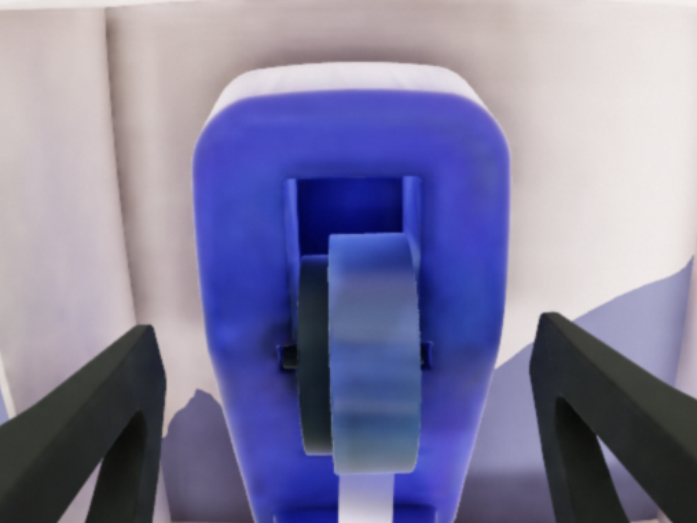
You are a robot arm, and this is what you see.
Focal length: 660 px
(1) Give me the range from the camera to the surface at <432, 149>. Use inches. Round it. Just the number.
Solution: 4
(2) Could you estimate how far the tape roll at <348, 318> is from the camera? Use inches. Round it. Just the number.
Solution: 4
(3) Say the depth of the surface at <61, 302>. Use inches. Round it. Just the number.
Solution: 5
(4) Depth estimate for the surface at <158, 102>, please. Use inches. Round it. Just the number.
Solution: 6
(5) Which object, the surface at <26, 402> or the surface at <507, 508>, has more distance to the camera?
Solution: surface at <507, 508>
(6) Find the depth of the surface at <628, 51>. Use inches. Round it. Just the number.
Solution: 6
